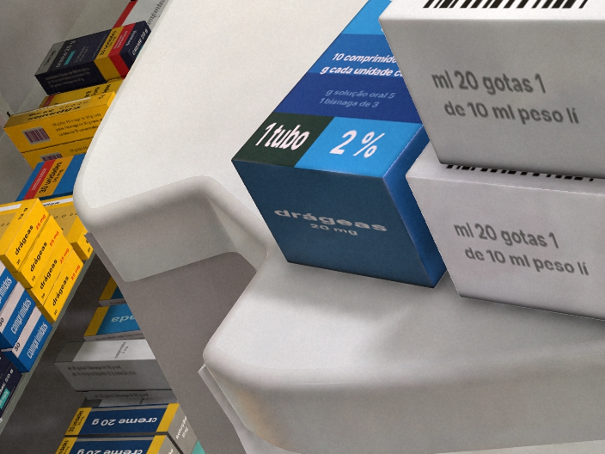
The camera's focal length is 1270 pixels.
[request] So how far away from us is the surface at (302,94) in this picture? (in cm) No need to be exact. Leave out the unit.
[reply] 44
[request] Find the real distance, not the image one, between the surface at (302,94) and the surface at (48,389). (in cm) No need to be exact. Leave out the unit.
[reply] 114
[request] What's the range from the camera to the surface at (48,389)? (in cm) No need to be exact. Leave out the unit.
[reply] 151
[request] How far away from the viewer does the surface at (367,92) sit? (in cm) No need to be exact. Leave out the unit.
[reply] 42
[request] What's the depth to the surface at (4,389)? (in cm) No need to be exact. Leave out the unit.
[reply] 113
